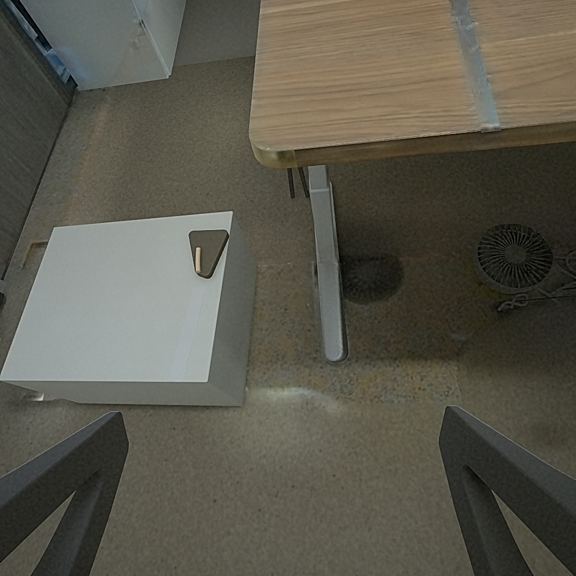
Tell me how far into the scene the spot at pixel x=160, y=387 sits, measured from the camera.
93.0 centimetres.
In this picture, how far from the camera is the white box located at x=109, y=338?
94.1 centimetres.
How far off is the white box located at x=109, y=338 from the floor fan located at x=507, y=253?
109.1 centimetres.
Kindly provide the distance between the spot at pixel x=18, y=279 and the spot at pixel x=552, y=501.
174.9 centimetres.
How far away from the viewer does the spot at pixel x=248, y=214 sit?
143.6 centimetres.
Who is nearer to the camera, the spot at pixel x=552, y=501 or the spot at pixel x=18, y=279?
The spot at pixel x=552, y=501.
